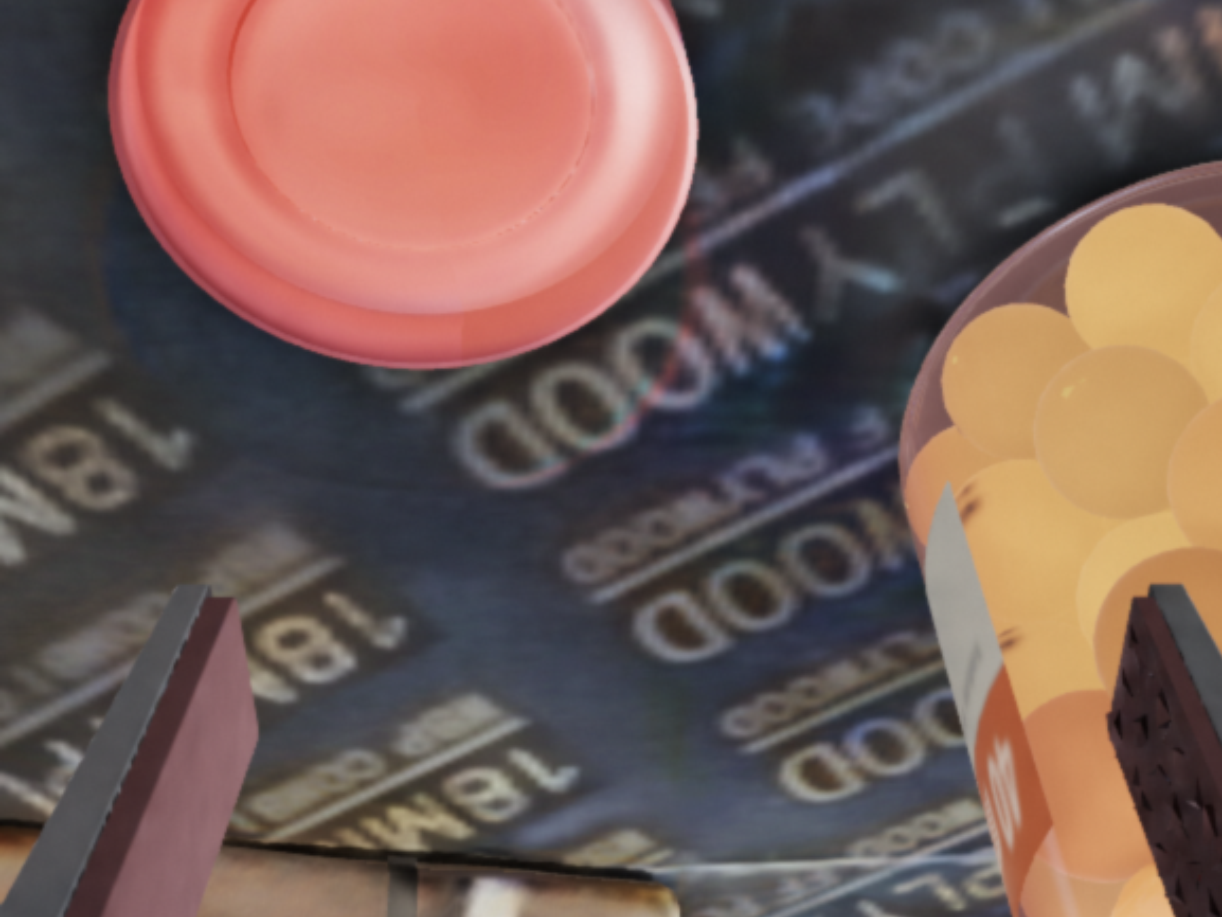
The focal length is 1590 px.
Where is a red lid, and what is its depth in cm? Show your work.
Position in the image: (507, 145)
Edge pixels: (108, 96), (694, 96)
Span in pixels = 694 − 108 = 586 px
Actual span ≈ 12.9 cm
Distance = focal length × actual span / span in pixels = 1590 × 12.9 / 586 = 35.0 cm
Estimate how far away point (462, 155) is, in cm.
37.2
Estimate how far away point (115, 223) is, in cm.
38.2
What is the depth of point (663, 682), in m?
0.509
